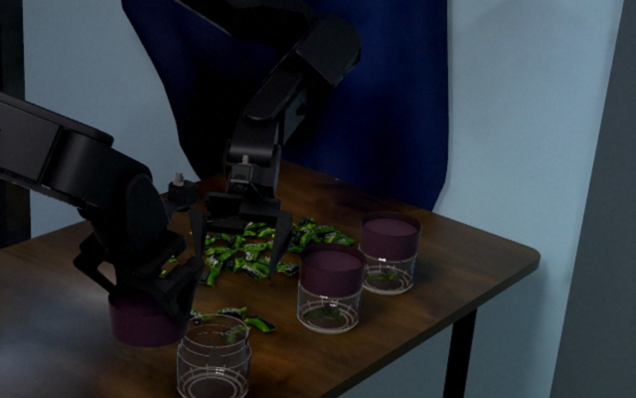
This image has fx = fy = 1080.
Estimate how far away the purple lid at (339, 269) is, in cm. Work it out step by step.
Physical span ≈ 8.9 cm
Edges: (300, 269), (364, 269)
Span in the image = 364 - 300 = 64 px
Distance = focal length * physical span / span in the image = 1080 * 8.9 / 64 = 150.2 cm
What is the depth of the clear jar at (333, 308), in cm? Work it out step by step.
Physical span ≈ 8.8 cm
Edges: (297, 306), (359, 311)
Span in the image = sqrt((359 - 297)^2 + (311 - 306)^2) = 62 px
Distance = focal length * physical span / span in the image = 1080 * 8.8 / 62 = 153.3 cm
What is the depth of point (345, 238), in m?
1.789
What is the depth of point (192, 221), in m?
1.418
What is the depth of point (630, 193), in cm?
170.1
